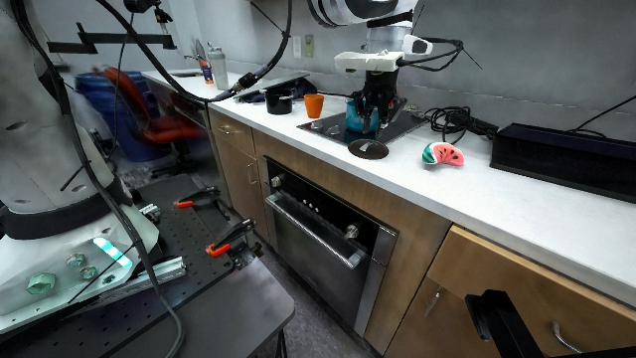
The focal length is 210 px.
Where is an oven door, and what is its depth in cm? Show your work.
Pixel: (298, 238)
Opposite edges: (265, 190), (376, 301)
Apparent size = sqrt((376 - 265)^2 + (301 - 190)^2) = 157 px
Actual size: about 59.7 cm
Depth = focal length * actual size / apparent size = 210 * 59.7 / 157 = 79.9 cm
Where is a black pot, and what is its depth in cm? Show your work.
Pixel: (282, 103)
Opposite edges: (265, 102), (291, 102)
Apparent size = 291 - 265 = 26 px
Actual size: about 10.4 cm
Depth = focal length * actual size / apparent size = 210 * 10.4 / 26 = 84.0 cm
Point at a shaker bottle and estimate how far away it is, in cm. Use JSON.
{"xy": [217, 60], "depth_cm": 116.5}
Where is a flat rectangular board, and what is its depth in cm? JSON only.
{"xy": [255, 90], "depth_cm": 97.2}
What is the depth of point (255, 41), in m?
1.566
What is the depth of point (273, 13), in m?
1.335
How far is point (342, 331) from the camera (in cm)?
96.6
